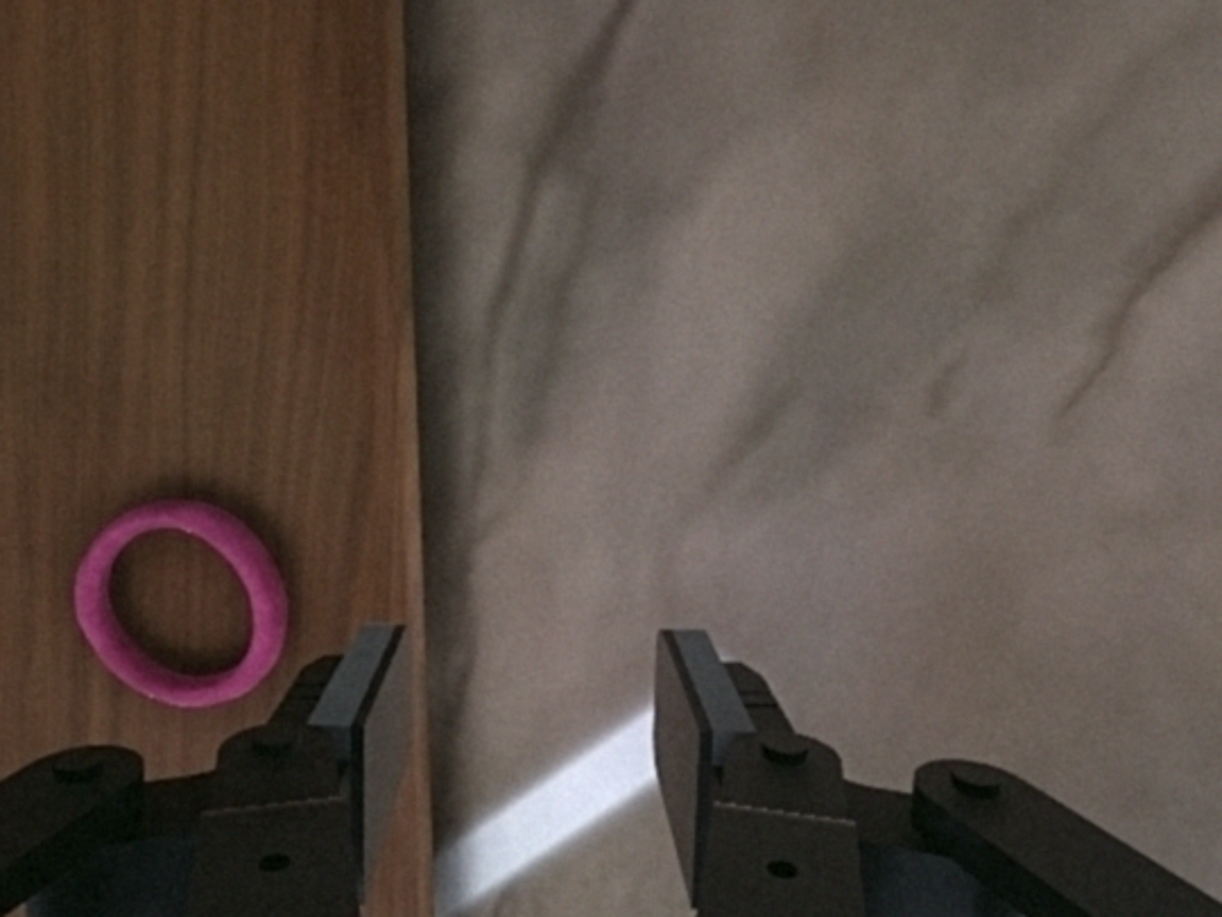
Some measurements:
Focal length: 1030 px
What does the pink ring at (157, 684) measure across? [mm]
40

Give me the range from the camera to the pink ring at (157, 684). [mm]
197

